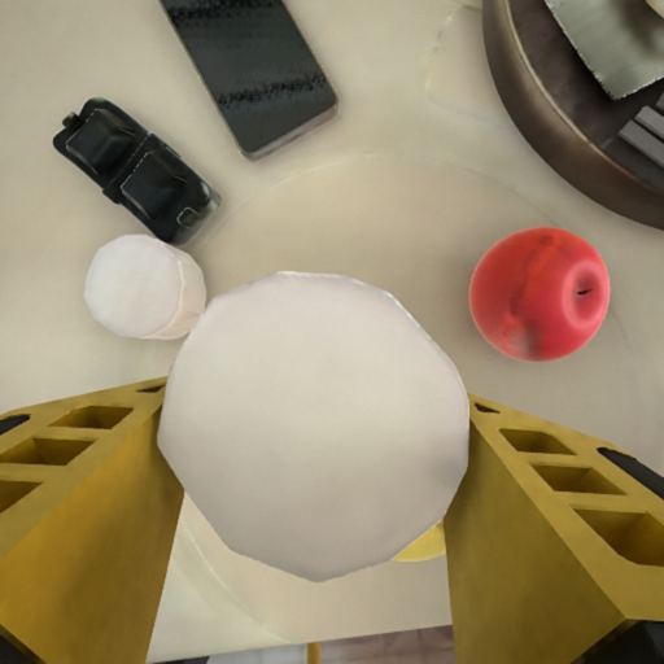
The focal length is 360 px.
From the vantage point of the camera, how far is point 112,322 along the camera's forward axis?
0.741 feet

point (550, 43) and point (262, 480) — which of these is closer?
point (262, 480)

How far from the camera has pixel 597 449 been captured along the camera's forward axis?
2.61 inches

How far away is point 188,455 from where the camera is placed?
0.223 feet

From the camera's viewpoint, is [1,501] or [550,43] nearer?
[1,501]

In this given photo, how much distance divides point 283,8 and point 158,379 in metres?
0.29

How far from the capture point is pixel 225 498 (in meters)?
0.07

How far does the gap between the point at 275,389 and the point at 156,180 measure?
8.75 inches

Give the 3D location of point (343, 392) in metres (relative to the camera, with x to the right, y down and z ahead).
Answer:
(0.002, 0.012, 0.070)

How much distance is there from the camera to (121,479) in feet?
0.19

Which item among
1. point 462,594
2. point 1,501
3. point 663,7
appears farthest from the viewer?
point 663,7

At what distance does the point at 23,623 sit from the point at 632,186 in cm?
29.7

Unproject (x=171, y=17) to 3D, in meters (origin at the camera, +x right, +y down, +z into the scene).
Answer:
(-0.115, -0.227, 0.263)

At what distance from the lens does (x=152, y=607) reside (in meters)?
0.07

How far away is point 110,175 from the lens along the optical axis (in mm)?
247

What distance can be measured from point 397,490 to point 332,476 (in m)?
0.01

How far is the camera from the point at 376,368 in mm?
71
